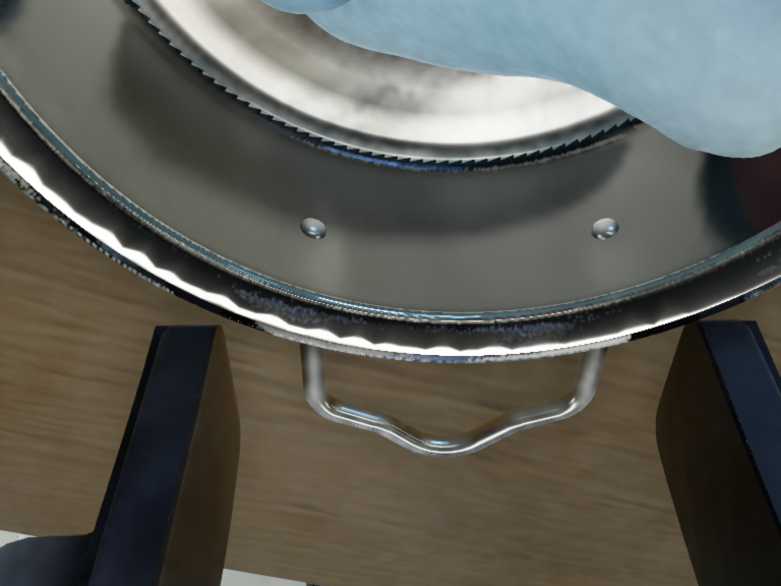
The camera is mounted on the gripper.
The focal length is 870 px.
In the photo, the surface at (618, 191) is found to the right of the gripper.
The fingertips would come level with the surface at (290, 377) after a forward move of 2.0 centimetres.
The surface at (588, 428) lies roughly 5.1 centimetres from the fingertips.
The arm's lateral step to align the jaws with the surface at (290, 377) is 2.4 centimetres to the left.
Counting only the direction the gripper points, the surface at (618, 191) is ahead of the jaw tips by 0.6 centimetres.
